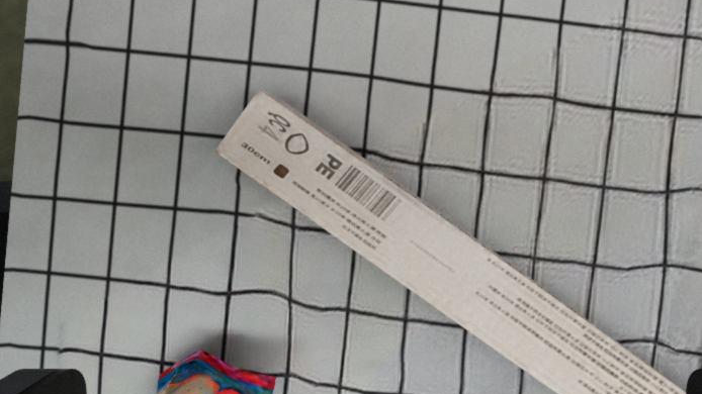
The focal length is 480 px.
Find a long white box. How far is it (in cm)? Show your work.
Position in the image: (270, 155)
Opposite edges: (446, 315), (492, 250)
Apparent span = √((492 − 446)² + (315 − 250)²) = 80 px
Physical span ≈ 4.3 cm
Distance from the camera = focal length × physical span / apparent span = 480 × 4.3 / 80 = 25.8 cm
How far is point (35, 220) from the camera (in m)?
0.30
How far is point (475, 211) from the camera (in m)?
0.30
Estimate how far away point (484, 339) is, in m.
0.26
